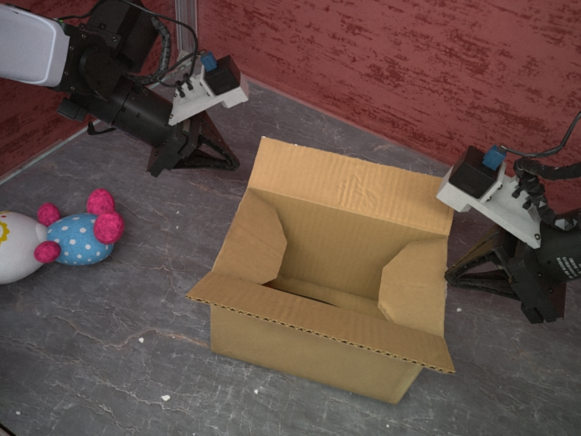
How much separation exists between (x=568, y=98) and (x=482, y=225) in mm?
225

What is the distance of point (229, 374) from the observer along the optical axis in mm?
582

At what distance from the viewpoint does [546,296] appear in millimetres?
395

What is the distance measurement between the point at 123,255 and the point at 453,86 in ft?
1.912

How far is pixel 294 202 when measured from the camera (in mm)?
567

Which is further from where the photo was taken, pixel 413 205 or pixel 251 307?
pixel 413 205

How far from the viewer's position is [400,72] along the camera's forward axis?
33.58 inches

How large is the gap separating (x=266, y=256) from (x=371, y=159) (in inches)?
16.00

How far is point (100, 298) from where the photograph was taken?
0.631 meters

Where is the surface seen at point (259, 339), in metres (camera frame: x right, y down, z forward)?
(-0.034, 0.135, 0.547)

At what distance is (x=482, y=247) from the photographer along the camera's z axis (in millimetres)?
448

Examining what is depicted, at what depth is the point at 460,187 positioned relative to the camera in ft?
1.353

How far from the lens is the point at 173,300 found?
25.24 inches

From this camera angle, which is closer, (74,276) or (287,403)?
(287,403)

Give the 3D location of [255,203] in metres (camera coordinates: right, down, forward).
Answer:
(-0.040, -0.017, 0.563)

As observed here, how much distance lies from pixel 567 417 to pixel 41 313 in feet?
2.136

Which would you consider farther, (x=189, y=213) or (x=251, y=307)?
(x=189, y=213)
